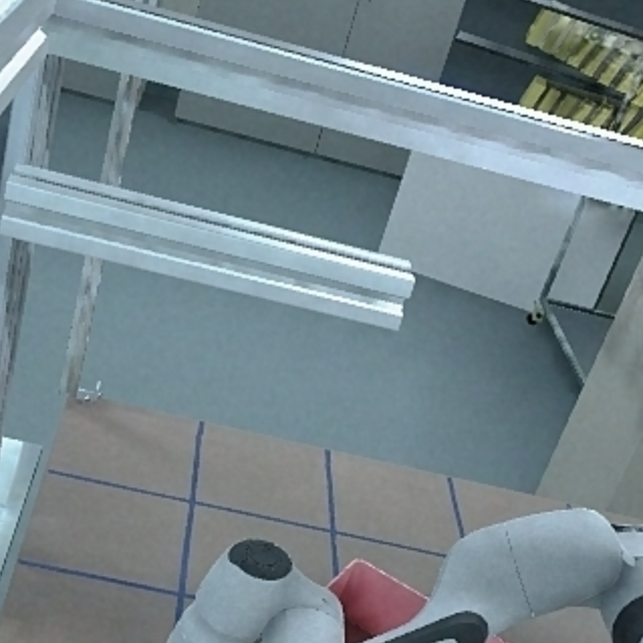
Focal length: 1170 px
How far does pixel (529, 577) lie from the point of view of this shot in feet?
4.1 feet

How far does pixel (627, 154) lie from the point of view of this shot in feet?
2.0 feet

How far does pixel (406, 529) lie from the point of view of this shot in feet?
6.5 feet

How far does pixel (158, 466) lie from the point of view of this shot in feet?
6.4 feet

How far does pixel (371, 559) lie from the point of view of this shot in feet?
6.2 feet

How far does pixel (240, 436) lie from the point of view of this shot in feet?
6.9 feet

